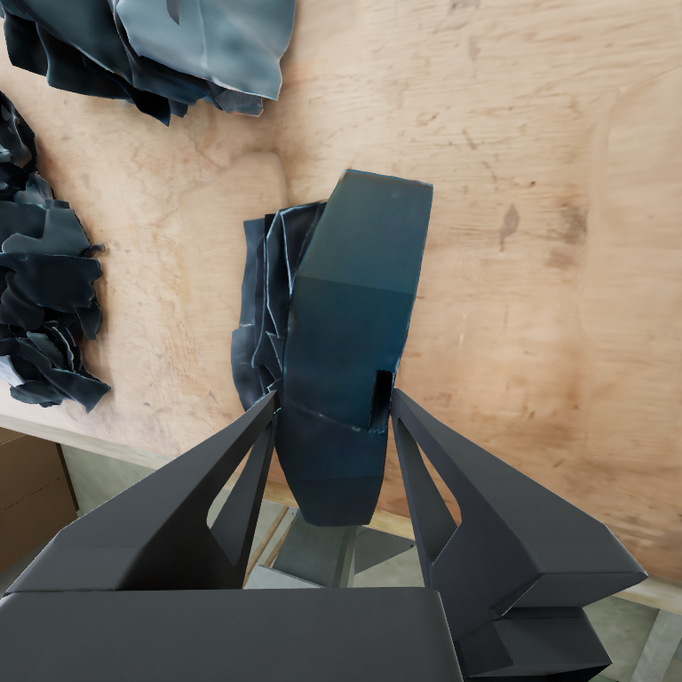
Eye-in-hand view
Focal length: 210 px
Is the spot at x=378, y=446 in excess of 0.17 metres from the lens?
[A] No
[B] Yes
A

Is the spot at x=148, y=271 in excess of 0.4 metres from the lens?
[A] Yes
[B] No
B

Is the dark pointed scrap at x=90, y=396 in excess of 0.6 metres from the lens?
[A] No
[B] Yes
A

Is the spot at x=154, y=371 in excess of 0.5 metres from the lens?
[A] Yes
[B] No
B

